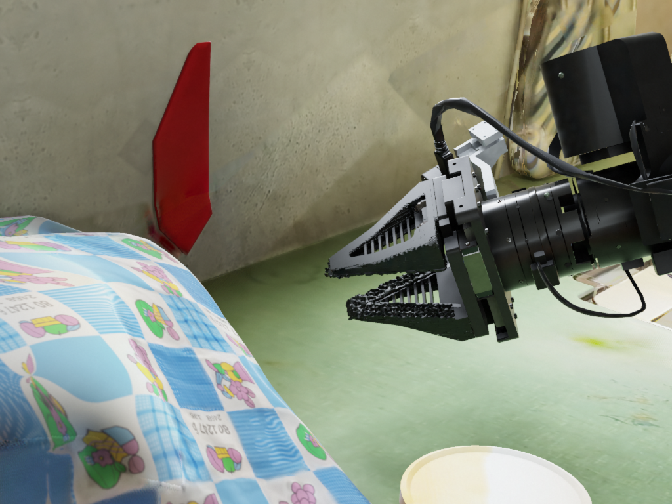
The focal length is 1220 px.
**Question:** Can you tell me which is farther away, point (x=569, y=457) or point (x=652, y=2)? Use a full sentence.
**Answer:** Of point (x=569, y=457) and point (x=652, y=2), the one farther from the camera is point (x=652, y=2).

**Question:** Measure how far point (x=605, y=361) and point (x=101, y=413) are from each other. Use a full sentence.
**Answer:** Measured in 3D, the distance from point (x=605, y=361) to point (x=101, y=413) is 46.0 centimeters.

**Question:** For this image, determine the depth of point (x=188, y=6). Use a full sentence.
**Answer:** Point (x=188, y=6) has a depth from the camera of 89.2 centimeters.

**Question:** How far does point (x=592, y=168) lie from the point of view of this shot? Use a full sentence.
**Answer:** The camera is separated from point (x=592, y=168) by 135.5 centimeters.

